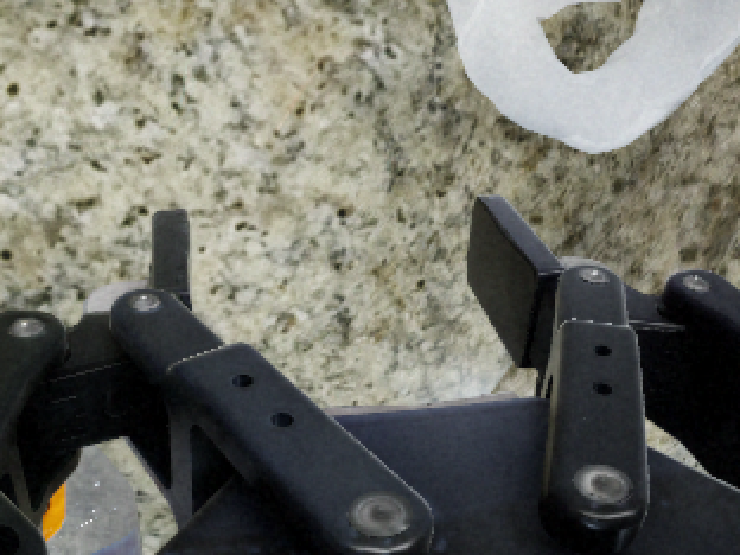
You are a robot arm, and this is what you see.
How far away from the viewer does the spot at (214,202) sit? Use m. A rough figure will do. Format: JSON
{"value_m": 0.33}
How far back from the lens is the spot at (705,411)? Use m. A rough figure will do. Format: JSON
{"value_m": 0.14}
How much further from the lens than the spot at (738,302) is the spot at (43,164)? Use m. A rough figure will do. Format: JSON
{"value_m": 0.17}
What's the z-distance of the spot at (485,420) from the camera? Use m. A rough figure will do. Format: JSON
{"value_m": 0.10}
